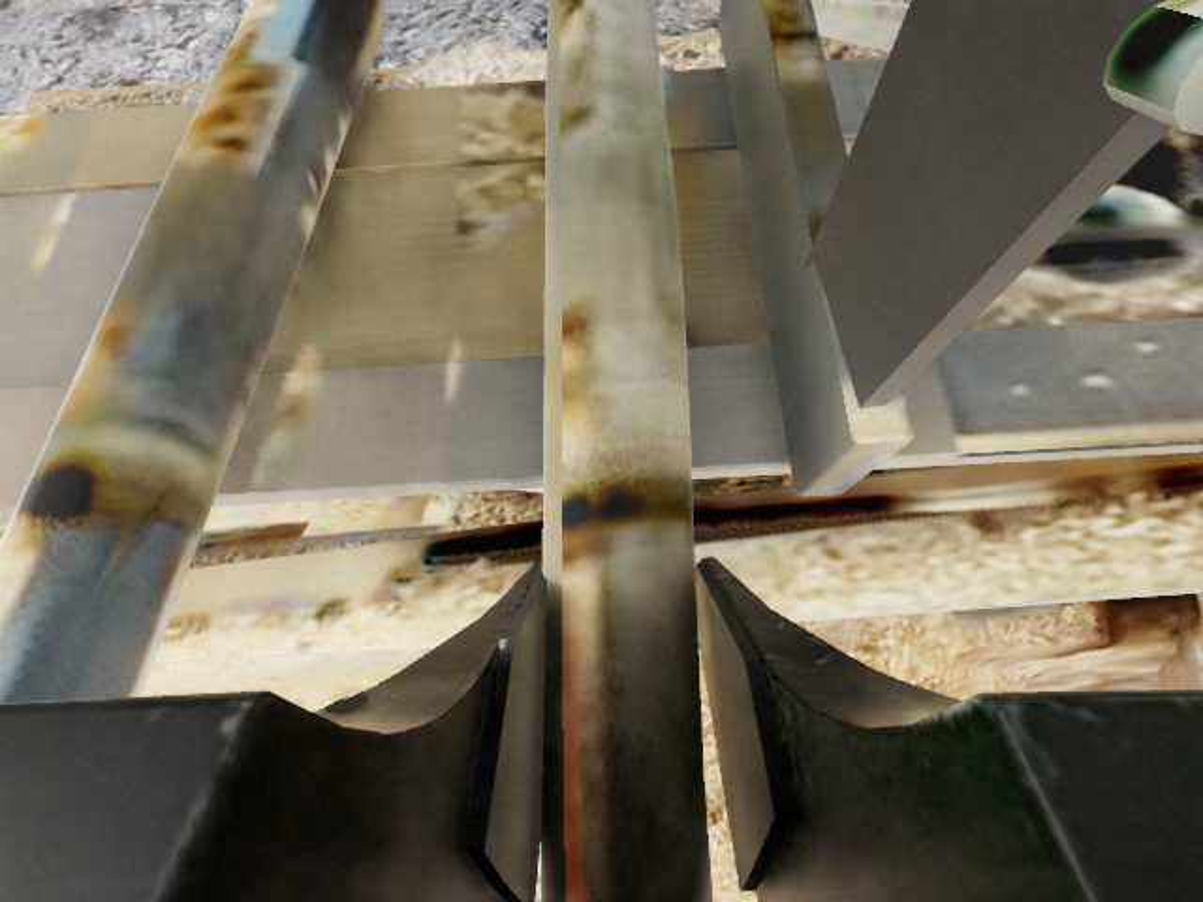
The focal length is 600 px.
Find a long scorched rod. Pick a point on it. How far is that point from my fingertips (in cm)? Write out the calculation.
Where the fingertips would meet: at (622, 555), depth ≈ 14.2 cm
Long scorched rod: at (600, 265), depth ≈ 14.1 cm
Ahead = object depth - fingertip depth = 14.1 - 14.2 = -0.1 cm
Right of the fingertips ≈ -0.5 cm
Down from the fingertips ≈ -6.8 cm
Distance = sqrt(ahead^2 + right^2 + down^2) = sqrt((-0.1)^2 + (-0.5)^2 + (-6.8)^2) = 6.8 cm
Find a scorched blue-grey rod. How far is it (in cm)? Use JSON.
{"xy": [126, 410], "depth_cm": 14.2}
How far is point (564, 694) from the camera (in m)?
0.115
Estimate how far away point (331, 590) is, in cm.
41.0
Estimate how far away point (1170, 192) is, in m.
0.211
